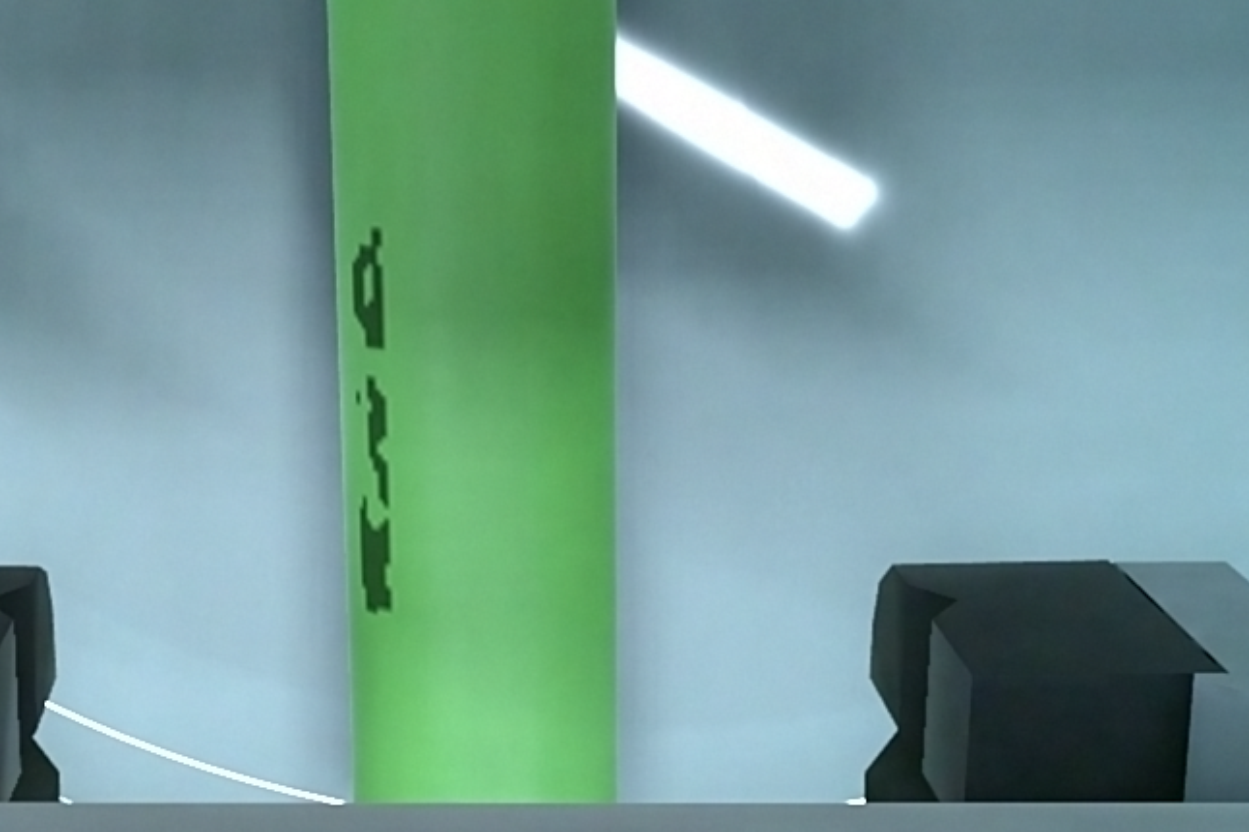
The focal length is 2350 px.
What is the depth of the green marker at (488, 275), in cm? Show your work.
True size ≈ 1.5 cm
Edges: (336, 277), (616, 274)
Apparent size = sqrt((616 - 336)^2 + (277 - 274)^2) = 280 px
Depth = focal length * true size / apparent size = 2350 * 1.5 / 280 = 12.6 cm
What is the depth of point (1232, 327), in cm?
14.7
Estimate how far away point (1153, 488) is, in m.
0.15
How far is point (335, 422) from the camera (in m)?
0.15
